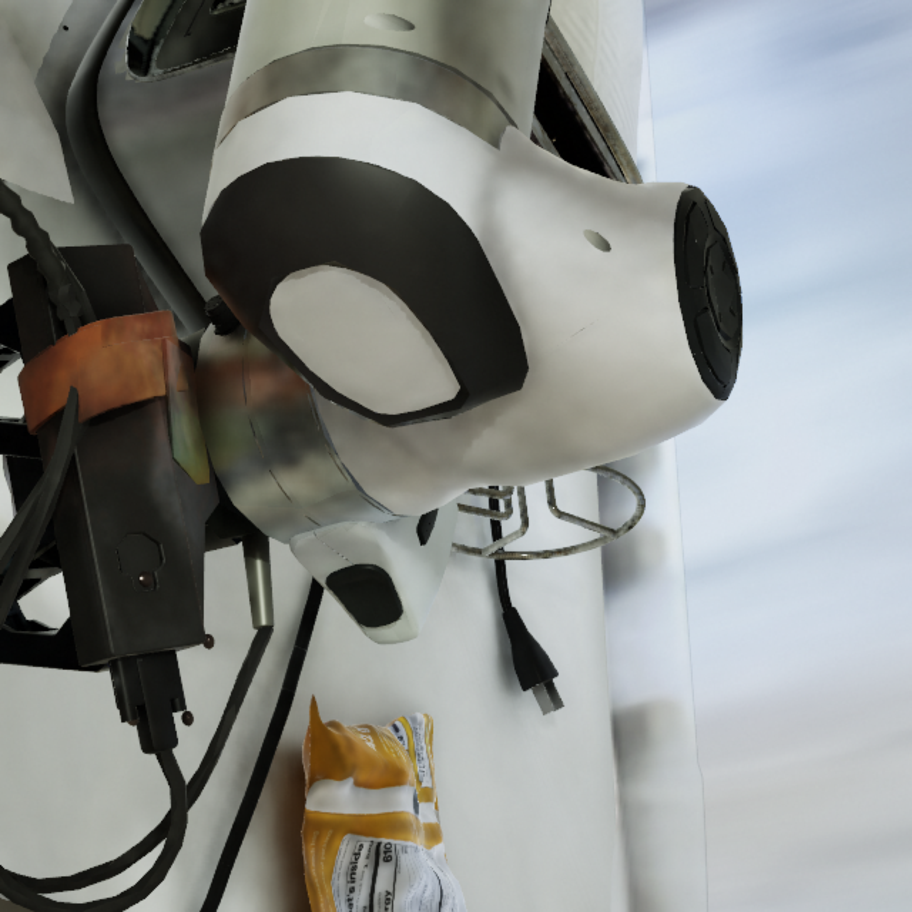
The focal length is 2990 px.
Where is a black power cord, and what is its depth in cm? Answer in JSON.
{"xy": [529, 676], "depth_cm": 164.1}
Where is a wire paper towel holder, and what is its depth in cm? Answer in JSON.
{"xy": [523, 527], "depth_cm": 161.1}
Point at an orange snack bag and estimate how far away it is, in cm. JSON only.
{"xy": [358, 845], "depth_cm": 143.8}
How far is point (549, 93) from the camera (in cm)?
147.2
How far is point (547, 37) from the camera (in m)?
1.464
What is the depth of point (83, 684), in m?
1.332
